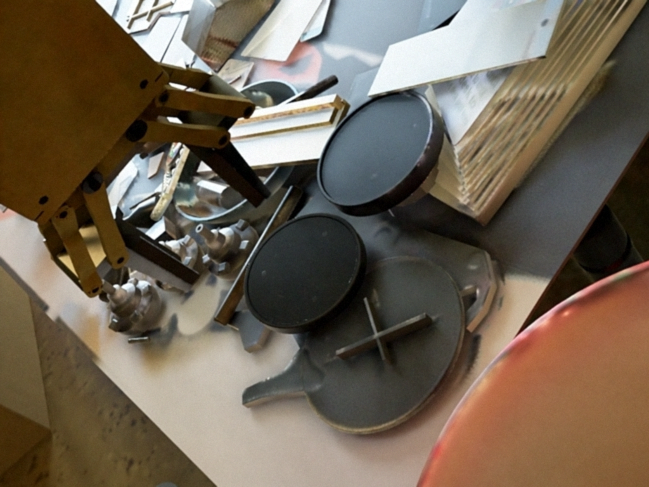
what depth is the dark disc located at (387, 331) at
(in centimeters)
Approx. 45.0 cm.
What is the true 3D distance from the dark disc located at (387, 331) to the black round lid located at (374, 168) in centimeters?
Approx. 9.2 cm.
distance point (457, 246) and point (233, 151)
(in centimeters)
Approx. 12.5 cm.
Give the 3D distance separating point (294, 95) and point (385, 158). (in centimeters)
Approx. 14.1 cm.
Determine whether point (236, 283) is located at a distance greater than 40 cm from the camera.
Yes.
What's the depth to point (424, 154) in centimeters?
Approx. 46.5 cm.
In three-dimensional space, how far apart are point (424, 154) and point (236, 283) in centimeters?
Approx. 15.1 cm.
